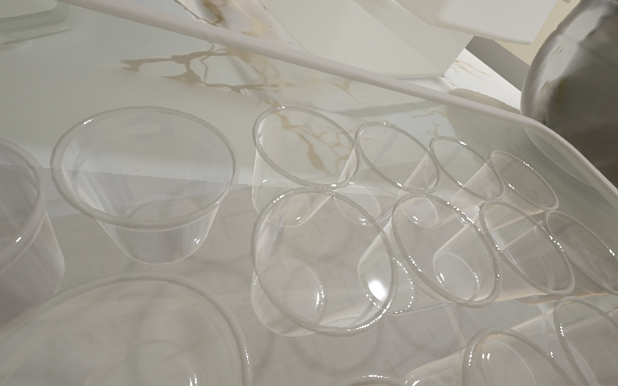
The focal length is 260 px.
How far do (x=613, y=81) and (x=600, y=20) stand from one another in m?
0.062

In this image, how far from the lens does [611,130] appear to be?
0.234 metres

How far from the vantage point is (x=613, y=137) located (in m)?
0.235

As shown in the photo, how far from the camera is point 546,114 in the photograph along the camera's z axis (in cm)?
28.1

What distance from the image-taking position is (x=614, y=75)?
224 millimetres

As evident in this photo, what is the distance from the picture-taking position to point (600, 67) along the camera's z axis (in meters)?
0.232

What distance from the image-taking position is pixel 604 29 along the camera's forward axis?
23.2 cm

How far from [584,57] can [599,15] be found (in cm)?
3.8

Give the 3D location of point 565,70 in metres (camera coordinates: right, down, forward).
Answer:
(0.253, -0.121, 0.258)

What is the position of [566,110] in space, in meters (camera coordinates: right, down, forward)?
(0.256, -0.082, 0.260)

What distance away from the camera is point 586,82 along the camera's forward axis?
241 millimetres

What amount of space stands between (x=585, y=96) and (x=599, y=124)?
28mm

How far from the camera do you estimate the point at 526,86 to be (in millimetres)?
314

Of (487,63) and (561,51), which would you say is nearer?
(561,51)

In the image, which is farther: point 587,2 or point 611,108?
point 587,2

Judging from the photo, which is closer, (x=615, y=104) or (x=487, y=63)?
(x=615, y=104)
